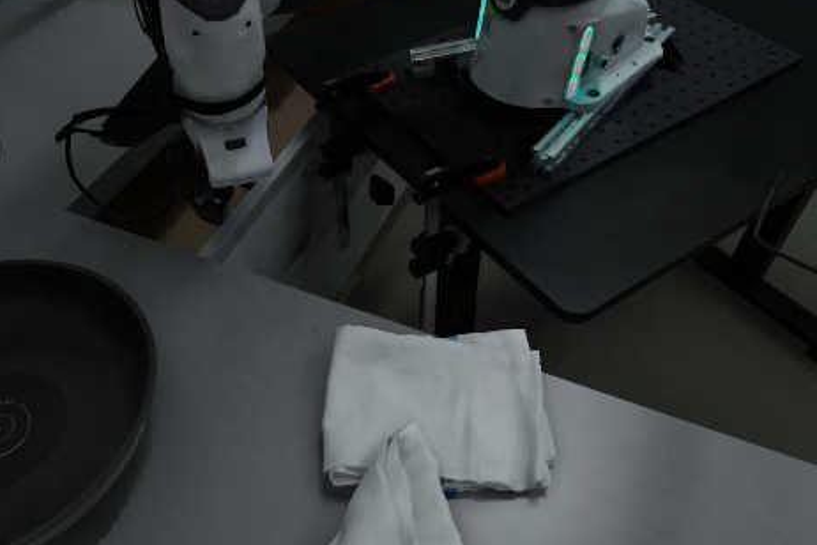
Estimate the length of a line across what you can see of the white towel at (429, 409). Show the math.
Actual span ~ 18.7 cm
Edges: (324, 409), (544, 409)
Span in pixels = 544 - 324 = 220 px
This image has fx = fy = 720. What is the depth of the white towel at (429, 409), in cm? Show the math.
Depth = focal length * actual span / span in pixels = 720 * 18.7 / 220 = 61.2 cm
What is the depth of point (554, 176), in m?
0.744
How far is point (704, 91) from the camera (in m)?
0.822
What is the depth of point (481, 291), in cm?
194.2
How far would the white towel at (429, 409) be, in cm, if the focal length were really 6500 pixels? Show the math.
Depth = focal length * actual span / span in pixels = 6500 * 18.7 / 220 = 552.5 cm
